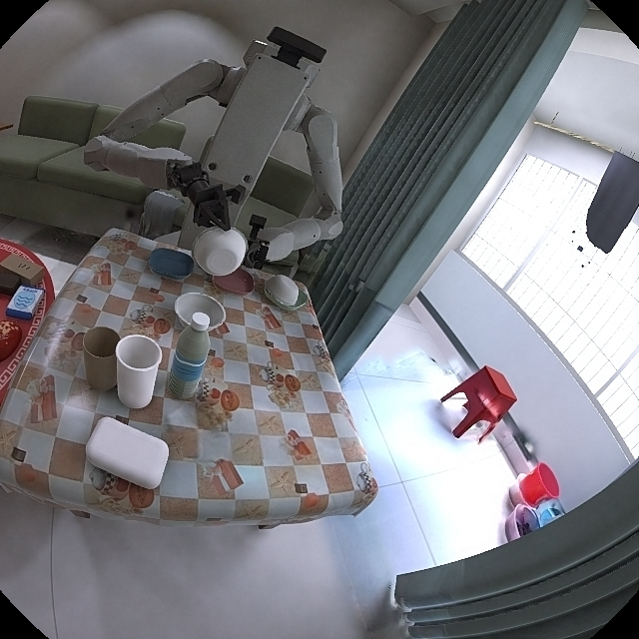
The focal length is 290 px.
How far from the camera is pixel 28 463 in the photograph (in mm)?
239

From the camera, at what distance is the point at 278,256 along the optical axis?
0.91 m

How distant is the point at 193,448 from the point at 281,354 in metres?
0.37

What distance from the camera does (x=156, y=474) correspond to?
336 millimetres

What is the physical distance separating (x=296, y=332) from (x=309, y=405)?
266 mm

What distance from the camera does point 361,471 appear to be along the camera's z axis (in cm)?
57.7

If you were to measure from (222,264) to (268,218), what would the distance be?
4.196ft

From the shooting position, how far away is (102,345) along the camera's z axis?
43.7 centimetres

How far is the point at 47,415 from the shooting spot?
31.5cm

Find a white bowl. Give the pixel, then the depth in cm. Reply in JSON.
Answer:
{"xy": [209, 249], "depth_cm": 57.5}

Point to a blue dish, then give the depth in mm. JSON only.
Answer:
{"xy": [181, 270], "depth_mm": 816}

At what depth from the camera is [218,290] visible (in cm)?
84.5

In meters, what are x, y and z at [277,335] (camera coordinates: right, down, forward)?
(-0.122, 0.047, 0.821)

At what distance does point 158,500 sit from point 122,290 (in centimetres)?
53.3

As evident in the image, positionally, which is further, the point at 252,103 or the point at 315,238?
the point at 315,238

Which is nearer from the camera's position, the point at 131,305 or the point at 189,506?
the point at 189,506

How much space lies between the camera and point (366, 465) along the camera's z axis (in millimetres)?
597

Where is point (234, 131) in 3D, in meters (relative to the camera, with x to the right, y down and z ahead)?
(-0.253, -0.559, 0.705)

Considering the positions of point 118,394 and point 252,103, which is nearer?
point 118,394
